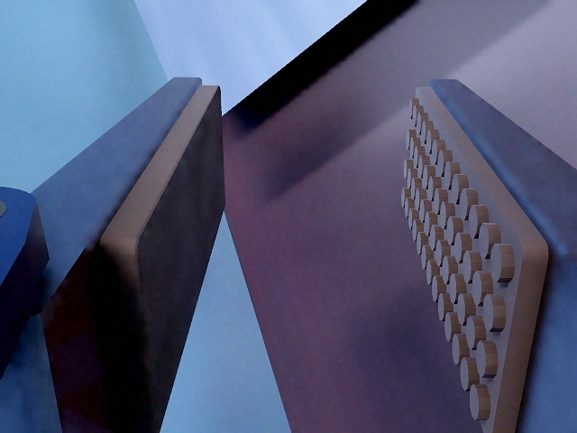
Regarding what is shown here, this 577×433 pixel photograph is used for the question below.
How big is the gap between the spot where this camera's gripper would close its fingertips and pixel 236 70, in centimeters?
6.8

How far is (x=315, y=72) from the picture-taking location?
193 millimetres

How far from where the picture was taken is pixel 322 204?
0.190 metres

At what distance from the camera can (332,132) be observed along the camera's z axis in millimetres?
189

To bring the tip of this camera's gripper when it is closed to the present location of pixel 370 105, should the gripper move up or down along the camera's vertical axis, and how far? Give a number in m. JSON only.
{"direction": "up", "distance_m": 0.021}

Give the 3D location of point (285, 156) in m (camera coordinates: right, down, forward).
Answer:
(-0.001, -0.018, 0.196)

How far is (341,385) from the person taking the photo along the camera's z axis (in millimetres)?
185

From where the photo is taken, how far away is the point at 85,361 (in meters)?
0.047

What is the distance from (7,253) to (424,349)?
153 millimetres

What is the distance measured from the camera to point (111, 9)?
0.209 metres

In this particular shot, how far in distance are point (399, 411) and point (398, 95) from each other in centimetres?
8.8

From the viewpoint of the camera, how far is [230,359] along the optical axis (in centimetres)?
21.9

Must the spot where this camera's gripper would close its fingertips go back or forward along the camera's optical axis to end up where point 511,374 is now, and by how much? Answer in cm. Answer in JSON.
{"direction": "back", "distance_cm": 4.7}

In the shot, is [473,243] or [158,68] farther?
[158,68]

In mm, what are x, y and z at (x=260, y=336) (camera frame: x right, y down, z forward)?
(-10, 44, 235)

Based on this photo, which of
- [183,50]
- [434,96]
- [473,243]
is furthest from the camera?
[183,50]

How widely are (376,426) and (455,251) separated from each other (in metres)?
0.127

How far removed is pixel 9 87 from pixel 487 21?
121 millimetres

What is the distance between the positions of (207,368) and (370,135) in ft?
0.296

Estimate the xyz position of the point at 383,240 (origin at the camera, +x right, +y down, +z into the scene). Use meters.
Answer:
(0.027, 0.007, 0.181)

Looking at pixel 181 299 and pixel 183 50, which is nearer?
pixel 181 299

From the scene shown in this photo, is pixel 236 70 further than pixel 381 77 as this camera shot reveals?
No

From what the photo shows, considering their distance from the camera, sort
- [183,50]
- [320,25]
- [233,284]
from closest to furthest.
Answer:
[320,25] < [183,50] < [233,284]

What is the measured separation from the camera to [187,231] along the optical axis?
0.071m

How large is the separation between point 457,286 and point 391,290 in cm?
11.5

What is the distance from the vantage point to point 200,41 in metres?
0.168

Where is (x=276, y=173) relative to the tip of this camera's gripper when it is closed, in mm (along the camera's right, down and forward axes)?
(-8, -3, 97)
